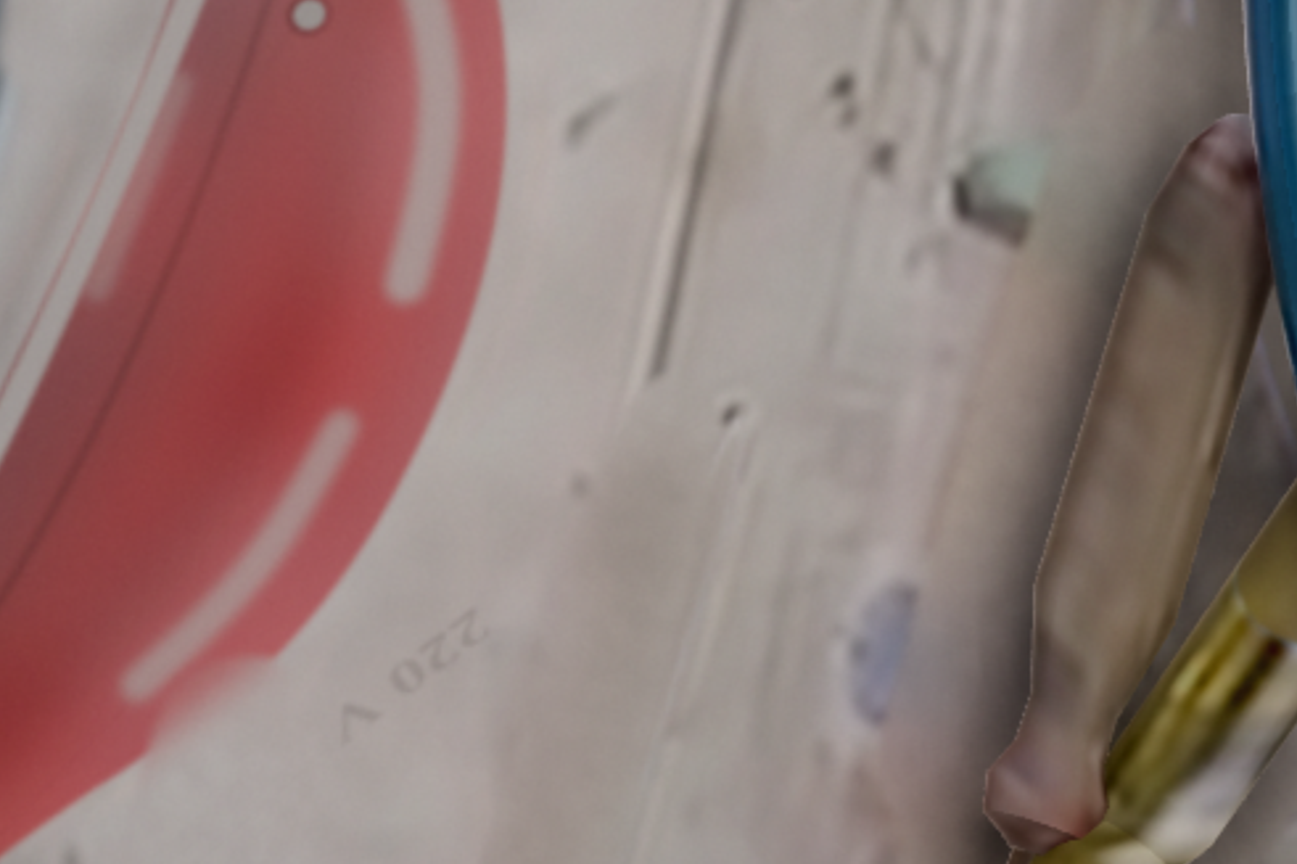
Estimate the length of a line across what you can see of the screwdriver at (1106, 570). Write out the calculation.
Real size ~ 1.5 cm
Opposite edges: (1043, 552), (1183, 593)
Apparent size = sqrt((1183 - 1043)**2 + (593 - 552)**2) = 146 px
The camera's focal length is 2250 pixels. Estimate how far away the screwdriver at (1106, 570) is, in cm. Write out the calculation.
Distance from the camera = focal length * real size / apparent size = 2250 * 1.5 / 146 = 23.1 cm
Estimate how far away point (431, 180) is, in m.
0.256
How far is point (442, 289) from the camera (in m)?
0.253
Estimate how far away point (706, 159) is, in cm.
25.7
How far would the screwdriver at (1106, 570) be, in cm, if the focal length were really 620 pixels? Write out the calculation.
Distance from the camera = focal length * real size / apparent size = 620 * 1.5 / 146 = 6.4 cm
